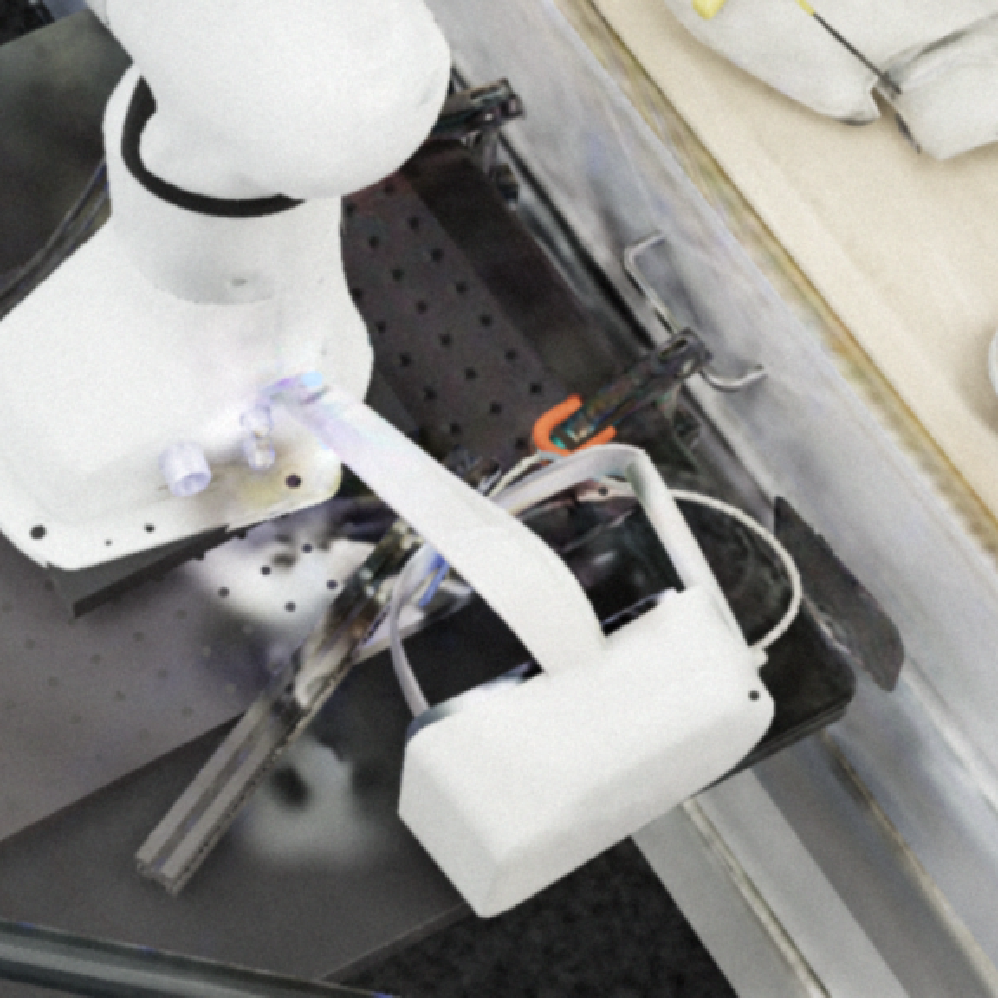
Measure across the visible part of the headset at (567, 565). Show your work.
Real span ≈ 16.2 cm
Opposite edges: (391, 651), (680, 511)
Span in pixels = √((680 − 391)² + (651 − 511)²) = 321 px
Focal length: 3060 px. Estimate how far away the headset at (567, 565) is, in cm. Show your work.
Distance = focal length × real span ÷ span in pixels = 3060 × 16.2 ÷ 321 = 154.4 cm
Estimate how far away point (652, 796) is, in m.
1.46
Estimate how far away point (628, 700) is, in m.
1.45
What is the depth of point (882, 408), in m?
1.53
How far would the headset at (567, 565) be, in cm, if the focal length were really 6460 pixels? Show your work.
Distance = focal length × real span ÷ span in pixels = 6460 × 16.2 ÷ 321 = 326.0 cm
